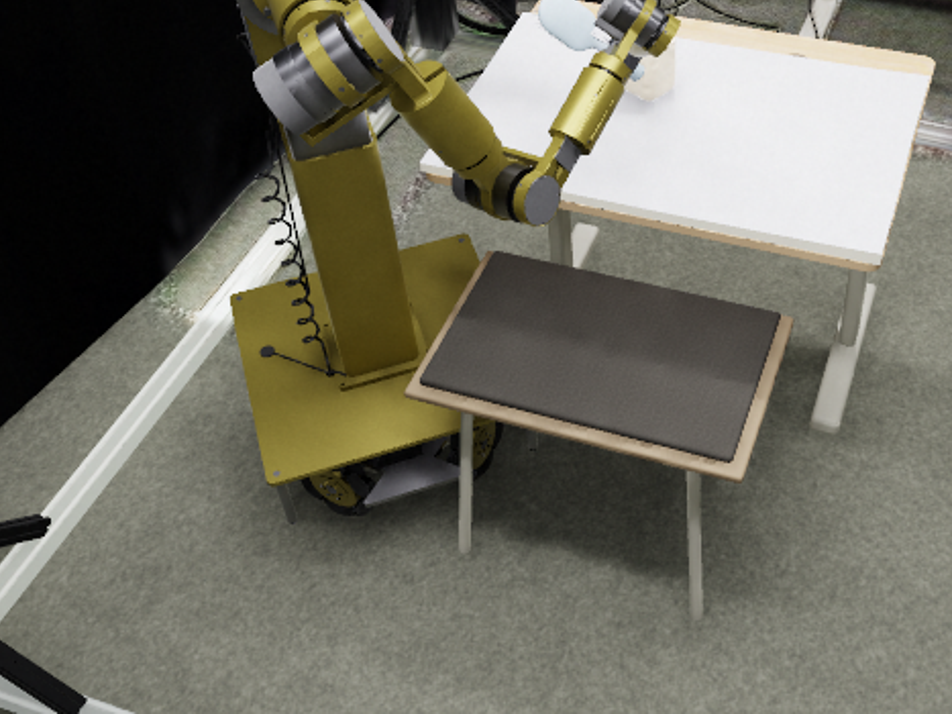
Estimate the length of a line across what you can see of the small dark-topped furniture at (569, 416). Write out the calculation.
Physical size: about 57.5 cm
Endpoints: (416, 372), (746, 468)
Size in the image = sqrt((746 - 416)^2 + (468 - 372)^2) = 344 px
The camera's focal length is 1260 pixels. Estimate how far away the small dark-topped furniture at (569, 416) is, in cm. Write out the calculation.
Depth = focal length * physical size / size in the image = 1260 * 57.5 / 344 = 210.6 cm
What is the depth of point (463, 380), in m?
2.12
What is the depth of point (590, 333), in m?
2.19
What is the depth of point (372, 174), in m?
2.05
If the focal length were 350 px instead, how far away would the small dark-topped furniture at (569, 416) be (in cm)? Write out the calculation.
Depth = focal length * physical size / size in the image = 350 * 57.5 / 344 = 58.5 cm
